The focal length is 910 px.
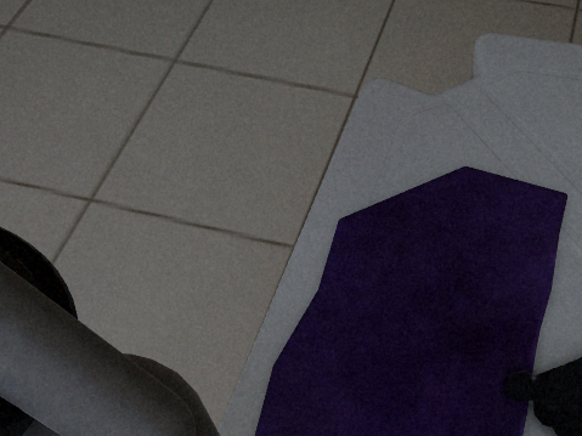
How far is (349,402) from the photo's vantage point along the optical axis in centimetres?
79.0

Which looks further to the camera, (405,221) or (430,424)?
(405,221)

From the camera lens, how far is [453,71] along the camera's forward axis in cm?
208.1

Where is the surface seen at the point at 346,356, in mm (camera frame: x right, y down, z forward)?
(51, 126, 821)

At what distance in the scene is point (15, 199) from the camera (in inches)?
76.70

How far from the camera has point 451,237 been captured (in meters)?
0.896

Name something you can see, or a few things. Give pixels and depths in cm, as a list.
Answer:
- purple cloth (356, 363): 81.5 cm

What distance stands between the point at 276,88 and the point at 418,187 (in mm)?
1196

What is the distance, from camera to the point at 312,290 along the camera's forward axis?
0.876 m

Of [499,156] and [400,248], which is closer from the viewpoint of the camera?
[400,248]

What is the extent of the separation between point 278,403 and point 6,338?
1.708 ft

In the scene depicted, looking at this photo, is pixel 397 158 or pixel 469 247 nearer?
pixel 469 247

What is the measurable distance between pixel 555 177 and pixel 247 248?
3.093 feet

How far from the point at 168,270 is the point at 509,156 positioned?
962 mm

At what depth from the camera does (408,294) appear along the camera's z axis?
858 millimetres

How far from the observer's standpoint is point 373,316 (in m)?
0.846

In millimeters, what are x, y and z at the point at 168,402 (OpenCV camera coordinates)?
(-41, 63, 313)

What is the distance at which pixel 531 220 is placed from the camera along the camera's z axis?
90.0 cm
